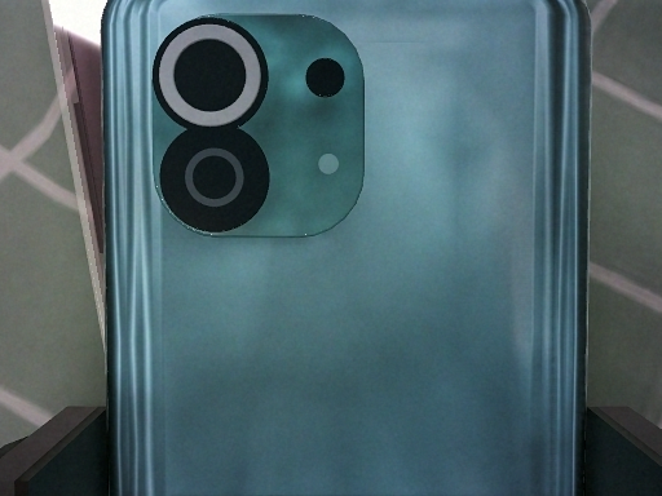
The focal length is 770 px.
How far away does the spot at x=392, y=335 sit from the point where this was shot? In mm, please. In camera coordinates, the spot at x=392, y=335 has a depth of 117 millimeters.
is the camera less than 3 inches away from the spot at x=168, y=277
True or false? False
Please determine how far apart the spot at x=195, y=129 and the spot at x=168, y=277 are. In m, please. Straight-line distance, the spot at x=195, y=129 to the spot at x=168, y=277: 0.023 meters.
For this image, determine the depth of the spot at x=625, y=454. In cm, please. From where the picture was taken, the spot at x=625, y=454 is about 10.5 centimeters away.
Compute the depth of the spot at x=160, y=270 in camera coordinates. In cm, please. The depth of the spot at x=160, y=270 is 11.6 centimeters.
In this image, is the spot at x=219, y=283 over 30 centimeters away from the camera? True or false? False
